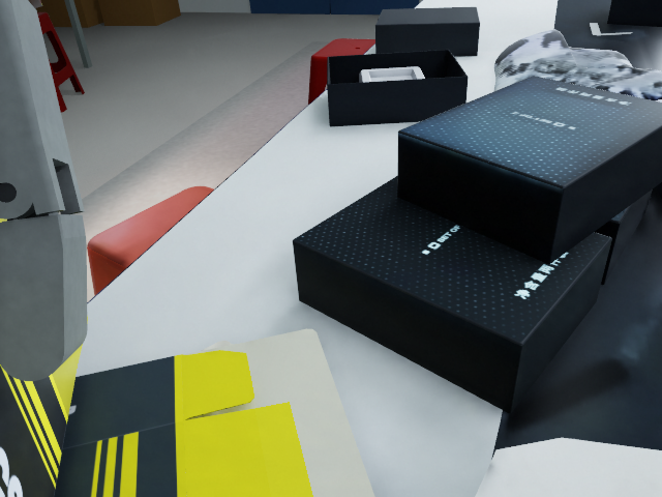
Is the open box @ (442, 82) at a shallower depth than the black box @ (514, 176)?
No
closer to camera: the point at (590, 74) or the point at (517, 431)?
Should be the point at (517, 431).
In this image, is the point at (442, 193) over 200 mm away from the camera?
Yes
